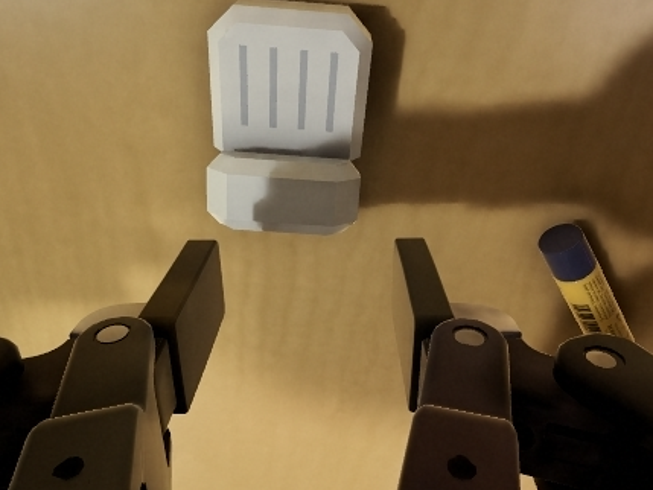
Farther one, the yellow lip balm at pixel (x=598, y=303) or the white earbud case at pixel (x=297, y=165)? The yellow lip balm.
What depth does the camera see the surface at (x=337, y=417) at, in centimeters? Approximately 25.0 cm.
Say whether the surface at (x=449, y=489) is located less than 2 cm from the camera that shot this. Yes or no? No.
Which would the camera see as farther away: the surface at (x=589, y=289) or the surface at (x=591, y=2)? The surface at (x=589, y=289).
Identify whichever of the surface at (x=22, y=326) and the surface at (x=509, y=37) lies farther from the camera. The surface at (x=22, y=326).
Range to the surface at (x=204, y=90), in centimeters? Approximately 16.0 cm.
